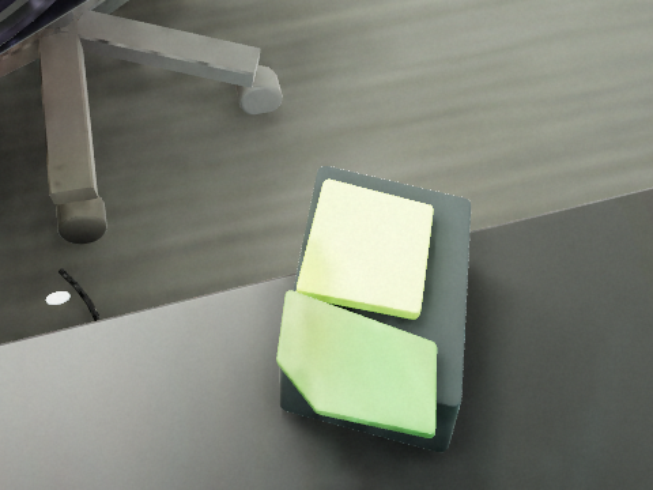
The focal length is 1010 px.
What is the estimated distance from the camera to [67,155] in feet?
4.220

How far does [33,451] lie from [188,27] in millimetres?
1294

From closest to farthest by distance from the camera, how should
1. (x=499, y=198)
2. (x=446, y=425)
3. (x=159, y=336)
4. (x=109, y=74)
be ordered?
(x=446, y=425) → (x=159, y=336) → (x=499, y=198) → (x=109, y=74)

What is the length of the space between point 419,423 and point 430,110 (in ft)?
3.899

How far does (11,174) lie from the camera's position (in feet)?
4.560

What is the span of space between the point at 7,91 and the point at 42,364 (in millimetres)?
1214

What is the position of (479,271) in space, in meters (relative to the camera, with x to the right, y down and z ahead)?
(0.057, 0.010, 0.377)

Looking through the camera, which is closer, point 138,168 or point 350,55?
point 138,168

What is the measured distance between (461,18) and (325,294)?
51.78 inches

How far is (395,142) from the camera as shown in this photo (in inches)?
56.07

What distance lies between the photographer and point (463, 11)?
5.192 ft

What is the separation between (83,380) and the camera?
0.352 metres

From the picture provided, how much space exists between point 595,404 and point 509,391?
0.096 feet

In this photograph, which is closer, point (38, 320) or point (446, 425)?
point (446, 425)

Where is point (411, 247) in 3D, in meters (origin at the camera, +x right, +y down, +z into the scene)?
(0.028, 0.001, 0.339)

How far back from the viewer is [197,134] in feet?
4.703

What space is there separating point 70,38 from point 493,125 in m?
0.598

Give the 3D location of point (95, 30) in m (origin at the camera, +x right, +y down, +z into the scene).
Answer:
(-0.314, -0.292, 1.380)

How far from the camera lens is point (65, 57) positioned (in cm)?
135.2

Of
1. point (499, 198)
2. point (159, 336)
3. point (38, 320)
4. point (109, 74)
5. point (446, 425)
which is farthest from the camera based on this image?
point (109, 74)

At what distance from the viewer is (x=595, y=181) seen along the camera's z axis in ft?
4.535

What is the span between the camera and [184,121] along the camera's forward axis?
56.97 inches

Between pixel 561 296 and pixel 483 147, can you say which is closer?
pixel 561 296
